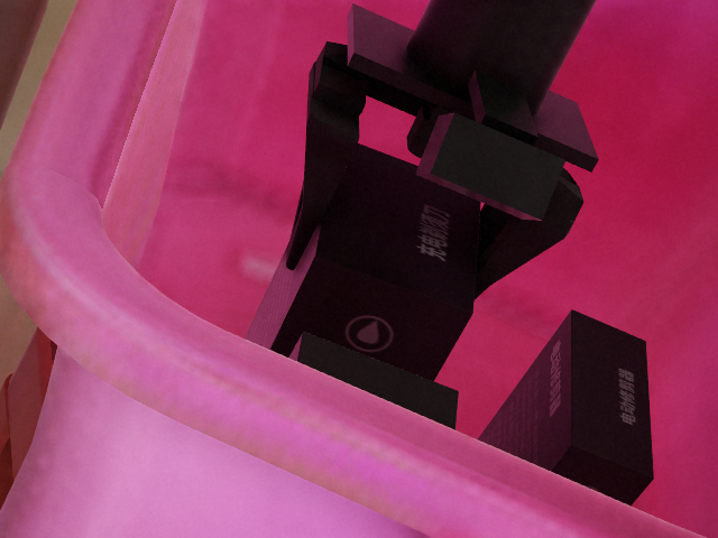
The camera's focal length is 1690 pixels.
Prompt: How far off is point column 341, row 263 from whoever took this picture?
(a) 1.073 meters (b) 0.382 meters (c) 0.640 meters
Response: (c)

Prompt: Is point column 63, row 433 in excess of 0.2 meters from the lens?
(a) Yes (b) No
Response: (a)

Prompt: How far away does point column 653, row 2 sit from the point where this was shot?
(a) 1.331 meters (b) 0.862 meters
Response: (b)

